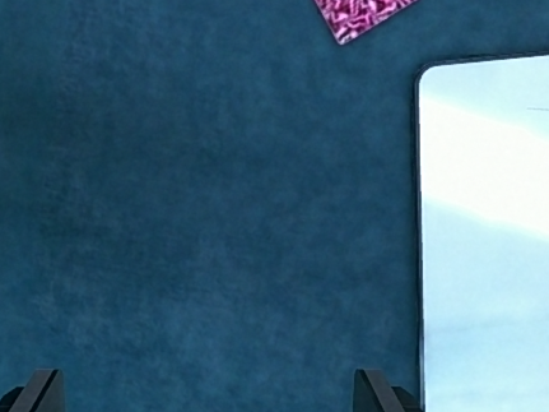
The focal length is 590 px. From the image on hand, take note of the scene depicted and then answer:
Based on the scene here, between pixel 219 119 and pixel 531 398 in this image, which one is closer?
pixel 219 119

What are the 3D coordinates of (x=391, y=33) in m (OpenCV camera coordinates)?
(0.071, -0.105, 0.372)

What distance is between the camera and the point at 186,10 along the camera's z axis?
0.36m

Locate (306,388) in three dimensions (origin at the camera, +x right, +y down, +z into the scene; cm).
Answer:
(2.2, 12.7, 41.7)

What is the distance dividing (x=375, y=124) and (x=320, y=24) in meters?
0.07

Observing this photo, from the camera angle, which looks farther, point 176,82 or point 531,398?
point 531,398

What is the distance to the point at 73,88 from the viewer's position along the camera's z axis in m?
0.36

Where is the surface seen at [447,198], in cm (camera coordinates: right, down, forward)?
(10.9, -0.5, 38.9)

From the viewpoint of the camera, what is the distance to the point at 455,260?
39.7 cm

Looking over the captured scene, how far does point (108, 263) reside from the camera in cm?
39.0

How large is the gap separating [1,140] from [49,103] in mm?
40

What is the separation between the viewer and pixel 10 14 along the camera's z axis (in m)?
0.35

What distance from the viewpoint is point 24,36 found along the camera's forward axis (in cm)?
35.7

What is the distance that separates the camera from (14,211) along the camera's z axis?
37.8 centimetres

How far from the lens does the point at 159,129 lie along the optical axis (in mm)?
374

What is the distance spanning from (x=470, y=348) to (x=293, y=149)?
180mm

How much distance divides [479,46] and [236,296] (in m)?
0.22

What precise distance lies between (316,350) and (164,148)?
0.17m

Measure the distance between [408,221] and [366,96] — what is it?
8.6 centimetres

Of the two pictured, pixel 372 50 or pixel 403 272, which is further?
pixel 403 272

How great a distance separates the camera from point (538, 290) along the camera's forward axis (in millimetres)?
405
